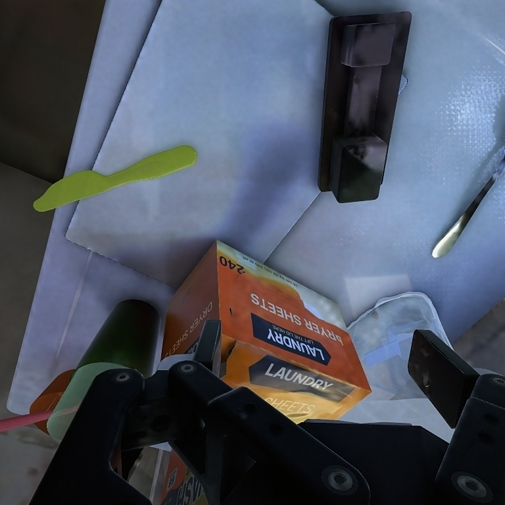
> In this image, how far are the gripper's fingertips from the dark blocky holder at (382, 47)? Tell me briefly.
The gap is 7.8 inches.
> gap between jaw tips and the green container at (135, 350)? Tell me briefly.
9.6 inches in a straight line.
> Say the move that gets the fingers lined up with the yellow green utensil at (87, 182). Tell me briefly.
7.2 inches to the left and 2.5 inches up, roughly.
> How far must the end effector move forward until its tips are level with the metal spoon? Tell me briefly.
Around 8.6 inches to go.
